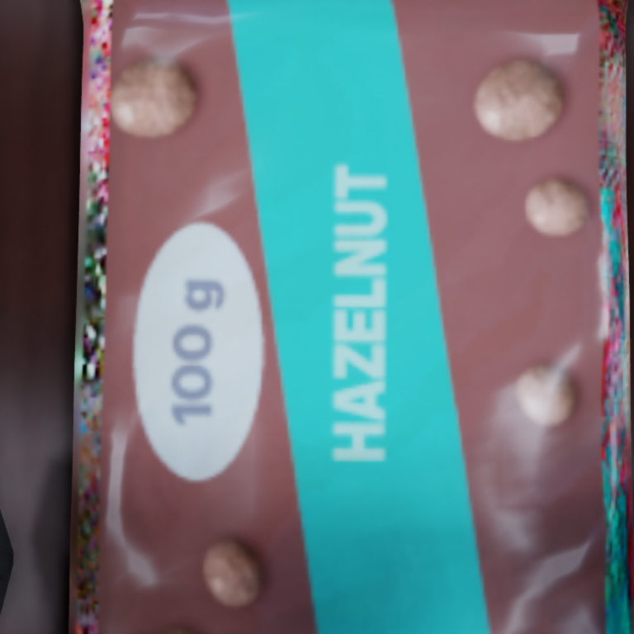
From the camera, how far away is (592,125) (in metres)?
0.109

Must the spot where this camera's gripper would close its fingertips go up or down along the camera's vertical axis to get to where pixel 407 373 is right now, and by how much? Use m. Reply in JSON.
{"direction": "up", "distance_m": 0.022}

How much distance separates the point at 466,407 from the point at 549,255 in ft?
0.085

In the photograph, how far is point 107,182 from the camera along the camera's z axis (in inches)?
4.27

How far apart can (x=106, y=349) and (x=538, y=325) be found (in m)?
0.064

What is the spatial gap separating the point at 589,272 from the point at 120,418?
73 millimetres

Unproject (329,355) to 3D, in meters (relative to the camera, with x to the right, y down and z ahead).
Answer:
(0.002, 0.006, 0.106)

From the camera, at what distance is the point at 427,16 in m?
0.110

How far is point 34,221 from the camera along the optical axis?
12.2 cm

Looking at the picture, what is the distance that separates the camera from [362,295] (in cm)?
10.7

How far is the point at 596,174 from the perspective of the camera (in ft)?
0.357

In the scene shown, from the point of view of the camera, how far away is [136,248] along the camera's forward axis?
0.107m

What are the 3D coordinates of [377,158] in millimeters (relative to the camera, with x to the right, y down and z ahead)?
(9, -24, 108)

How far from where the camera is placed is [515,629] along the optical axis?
0.104 meters

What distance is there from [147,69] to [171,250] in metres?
0.028

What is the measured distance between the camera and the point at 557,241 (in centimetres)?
10.8

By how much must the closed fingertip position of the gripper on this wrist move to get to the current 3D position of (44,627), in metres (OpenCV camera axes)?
(-0.047, 0.021, 0.009)

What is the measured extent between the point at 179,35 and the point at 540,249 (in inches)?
2.49

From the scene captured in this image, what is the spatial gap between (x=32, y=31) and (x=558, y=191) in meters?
0.092

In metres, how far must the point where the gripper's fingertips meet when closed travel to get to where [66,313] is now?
0.055

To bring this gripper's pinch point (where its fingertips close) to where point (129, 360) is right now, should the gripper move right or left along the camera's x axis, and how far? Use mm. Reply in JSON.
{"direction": "left", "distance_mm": 30}

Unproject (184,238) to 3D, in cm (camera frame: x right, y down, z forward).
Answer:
(-2.0, -1.2, 10.7)
